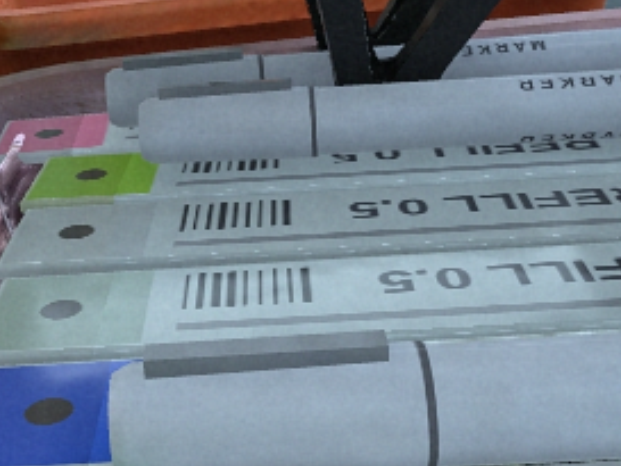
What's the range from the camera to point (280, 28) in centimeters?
35.5 cm
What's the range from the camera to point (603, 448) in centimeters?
12.0 cm
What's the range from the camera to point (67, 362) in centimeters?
15.0 cm
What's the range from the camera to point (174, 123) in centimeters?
21.0 cm
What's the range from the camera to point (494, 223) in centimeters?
18.6 cm
